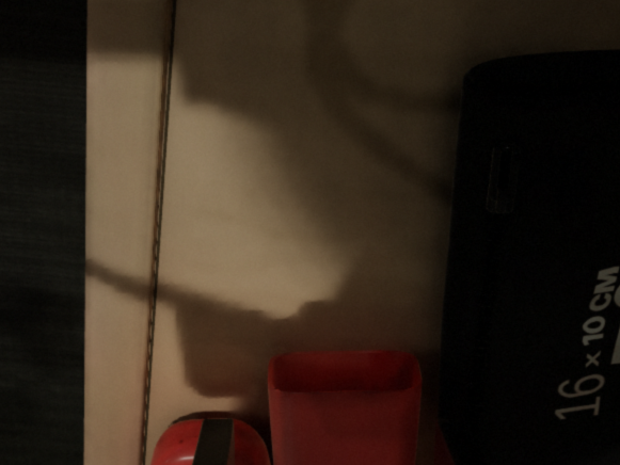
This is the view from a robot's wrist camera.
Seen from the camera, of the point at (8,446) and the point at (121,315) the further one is the point at (8,446).
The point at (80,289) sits 1029 millimeters from the camera.
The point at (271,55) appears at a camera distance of 182 millimeters.
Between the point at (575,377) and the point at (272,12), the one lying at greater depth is the point at (575,377).
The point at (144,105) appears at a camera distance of 184 millimeters.
